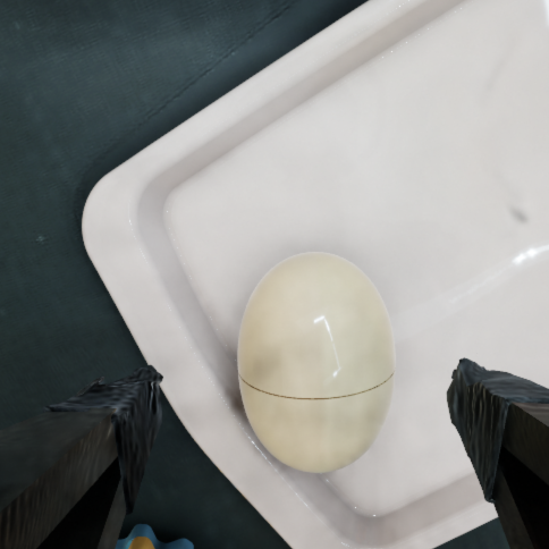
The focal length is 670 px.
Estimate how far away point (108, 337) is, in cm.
20.5
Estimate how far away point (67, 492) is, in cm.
9.9
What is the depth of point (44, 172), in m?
0.190
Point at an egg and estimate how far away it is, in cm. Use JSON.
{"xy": [296, 326], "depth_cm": 16.1}
